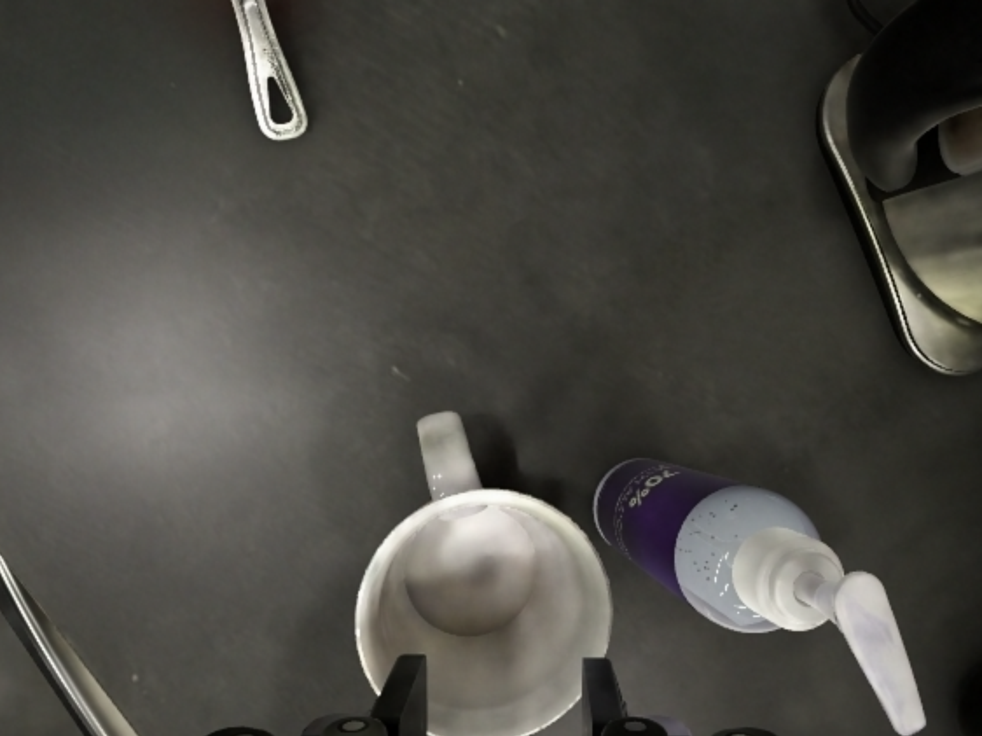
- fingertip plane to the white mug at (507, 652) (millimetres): 169
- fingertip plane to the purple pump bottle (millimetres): 52
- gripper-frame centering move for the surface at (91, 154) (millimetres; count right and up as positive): -188, 166
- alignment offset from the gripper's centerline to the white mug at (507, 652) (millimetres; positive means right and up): -6, -51
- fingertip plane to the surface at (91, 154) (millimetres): 186
